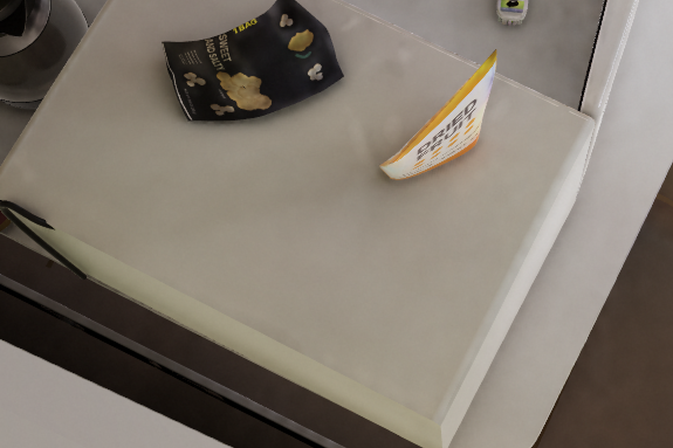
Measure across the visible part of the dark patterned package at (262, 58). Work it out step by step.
True span ≈ 16.9 cm
Opposite edges: (176, 94), (327, 31)
Span in the image = √((327 − 176)² + (94 − 31)²) = 164 px
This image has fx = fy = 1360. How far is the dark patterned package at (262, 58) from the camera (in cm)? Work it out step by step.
Distance = focal length × true span / span in the image = 1360 × 16.9 / 164 = 140.1 cm
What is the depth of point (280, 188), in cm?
141.1
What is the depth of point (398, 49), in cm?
145.8
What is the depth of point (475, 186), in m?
1.41
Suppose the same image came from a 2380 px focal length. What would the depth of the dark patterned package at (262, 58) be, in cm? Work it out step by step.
Distance = focal length × true span / span in the image = 2380 × 16.9 / 164 = 245.3 cm
